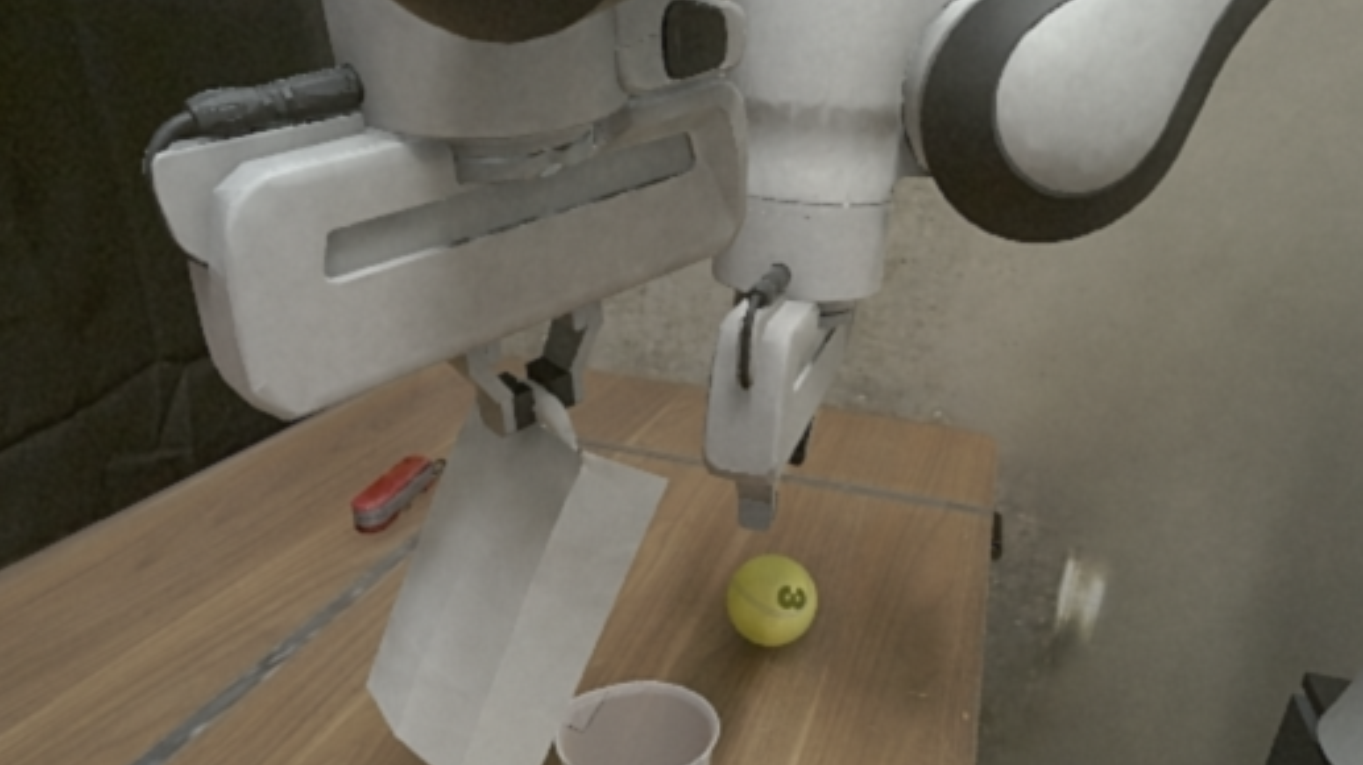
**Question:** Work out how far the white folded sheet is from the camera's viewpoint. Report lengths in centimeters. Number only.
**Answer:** 37.8

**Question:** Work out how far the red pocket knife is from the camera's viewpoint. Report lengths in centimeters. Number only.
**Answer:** 83.2

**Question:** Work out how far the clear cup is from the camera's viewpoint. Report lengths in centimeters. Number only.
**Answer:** 51.9

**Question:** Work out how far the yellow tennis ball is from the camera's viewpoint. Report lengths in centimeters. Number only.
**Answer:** 66.8

